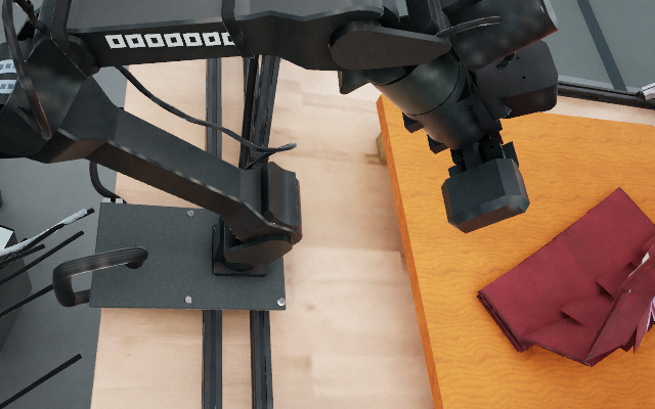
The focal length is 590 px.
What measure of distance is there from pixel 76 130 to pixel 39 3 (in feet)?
5.160

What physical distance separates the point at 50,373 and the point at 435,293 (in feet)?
1.473

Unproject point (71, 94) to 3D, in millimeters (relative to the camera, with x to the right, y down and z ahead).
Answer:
(-172, -74, 394)

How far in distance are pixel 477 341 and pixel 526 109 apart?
12.47 inches

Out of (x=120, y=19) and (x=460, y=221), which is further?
(x=460, y=221)

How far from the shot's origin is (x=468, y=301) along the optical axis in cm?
69.4

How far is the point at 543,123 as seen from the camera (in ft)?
2.926

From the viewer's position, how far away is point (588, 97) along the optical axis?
107.8 centimetres

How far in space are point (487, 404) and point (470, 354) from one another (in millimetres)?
55

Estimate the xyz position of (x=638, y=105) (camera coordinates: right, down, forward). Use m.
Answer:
(0.591, -0.188, 1.113)

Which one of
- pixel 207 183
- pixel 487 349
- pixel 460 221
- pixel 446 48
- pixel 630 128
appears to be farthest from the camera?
pixel 630 128

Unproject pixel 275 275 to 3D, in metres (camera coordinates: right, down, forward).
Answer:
(-0.061, 0.084, 0.696)

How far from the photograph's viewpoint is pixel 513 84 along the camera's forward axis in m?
0.442

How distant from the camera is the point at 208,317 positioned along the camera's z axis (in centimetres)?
65.2

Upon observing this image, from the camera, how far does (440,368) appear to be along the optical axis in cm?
64.0

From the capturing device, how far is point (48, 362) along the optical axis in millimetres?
1281

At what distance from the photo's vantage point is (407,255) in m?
0.715

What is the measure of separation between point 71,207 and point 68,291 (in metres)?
0.903

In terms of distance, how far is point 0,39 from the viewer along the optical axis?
164.4 cm

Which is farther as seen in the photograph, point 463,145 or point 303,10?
point 463,145

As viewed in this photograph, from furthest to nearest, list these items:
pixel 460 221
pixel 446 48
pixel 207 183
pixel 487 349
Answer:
pixel 487 349, pixel 207 183, pixel 460 221, pixel 446 48

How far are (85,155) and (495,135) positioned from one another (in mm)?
366

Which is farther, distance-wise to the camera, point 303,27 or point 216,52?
point 216,52
